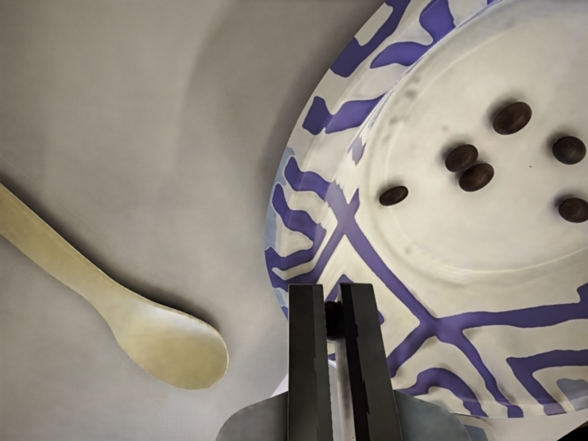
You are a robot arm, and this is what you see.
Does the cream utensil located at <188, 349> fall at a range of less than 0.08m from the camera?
no
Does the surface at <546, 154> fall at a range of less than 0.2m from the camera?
yes
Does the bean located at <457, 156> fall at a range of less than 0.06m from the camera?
no
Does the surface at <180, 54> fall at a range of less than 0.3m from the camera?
yes
